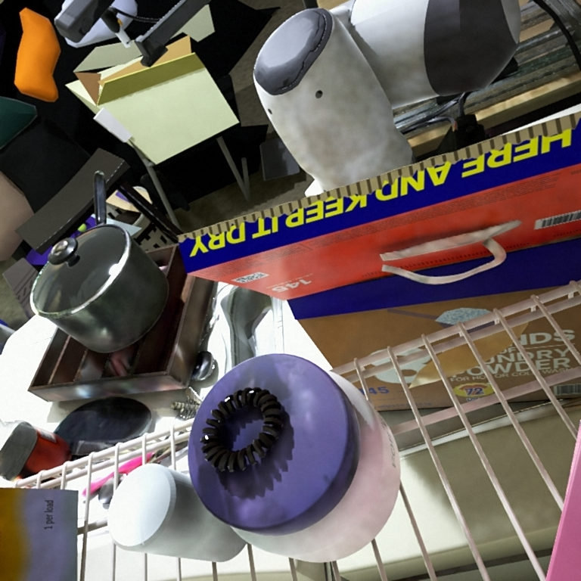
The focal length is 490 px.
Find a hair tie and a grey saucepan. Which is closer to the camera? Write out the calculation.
Hair tie: pixel (234, 457), depth ≈ 23.3 cm
Grey saucepan: pixel (145, 296), depth ≈ 78.8 cm
Depths: 23.3 < 78.8
Closer: hair tie
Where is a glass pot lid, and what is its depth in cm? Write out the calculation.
Pixel: (70, 284)
Opposite edges: (35, 313), (121, 226)
Apparent size = sqrt((121 - 35)^2 + (313 - 226)^2) = 122 px
True size ≈ 18.9 cm
Depth = focal length * true size / apparent size = 490 * 18.9 / 122 = 75.9 cm
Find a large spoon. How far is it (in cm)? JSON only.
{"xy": [203, 365], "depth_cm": 80.1}
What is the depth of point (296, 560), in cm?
51.0
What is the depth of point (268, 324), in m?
0.886
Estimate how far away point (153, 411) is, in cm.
79.9
